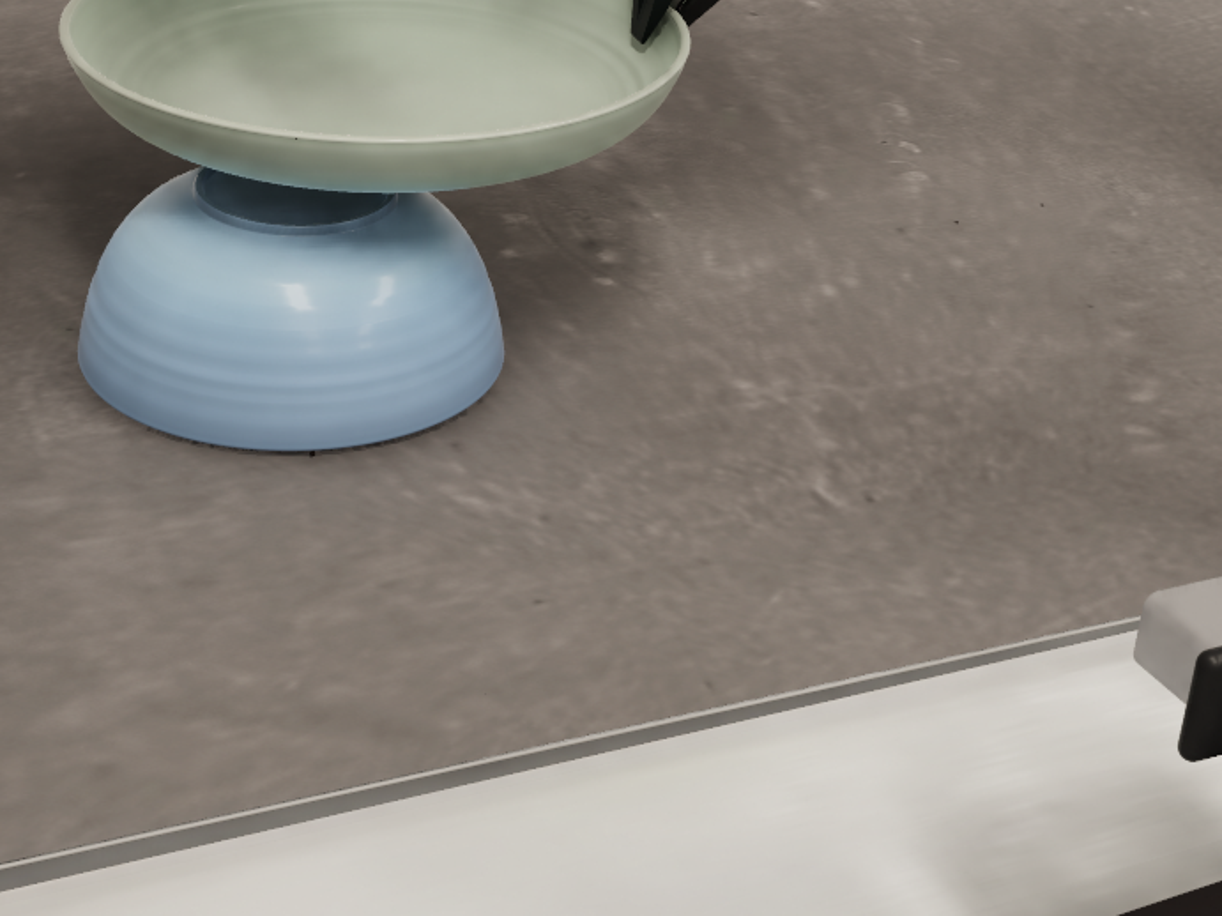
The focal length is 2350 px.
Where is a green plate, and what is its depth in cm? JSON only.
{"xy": [197, 29], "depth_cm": 79.5}
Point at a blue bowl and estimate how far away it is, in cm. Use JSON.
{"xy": [225, 282], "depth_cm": 69.6}
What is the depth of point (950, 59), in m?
1.073
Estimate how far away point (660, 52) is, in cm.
77.9
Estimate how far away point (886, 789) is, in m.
0.583
